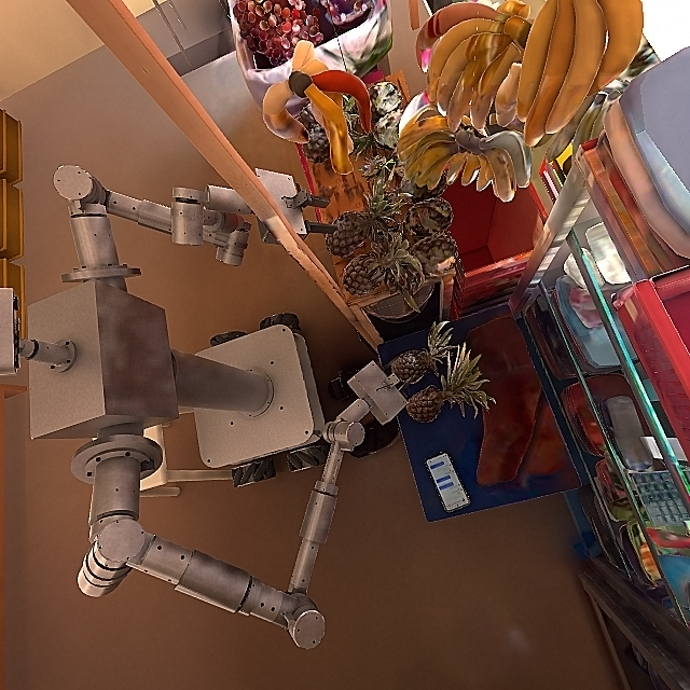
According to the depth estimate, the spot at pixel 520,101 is 588mm from the camera.
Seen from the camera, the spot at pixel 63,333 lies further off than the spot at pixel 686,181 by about 359mm.
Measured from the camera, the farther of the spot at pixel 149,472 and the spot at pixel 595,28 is the spot at pixel 149,472.
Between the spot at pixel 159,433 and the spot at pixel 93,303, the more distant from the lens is the spot at pixel 159,433.
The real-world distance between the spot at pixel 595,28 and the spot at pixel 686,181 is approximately 216mm.
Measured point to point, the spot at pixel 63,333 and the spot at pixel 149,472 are 348mm apart.
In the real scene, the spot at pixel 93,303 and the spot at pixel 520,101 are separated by 863mm, point to point.
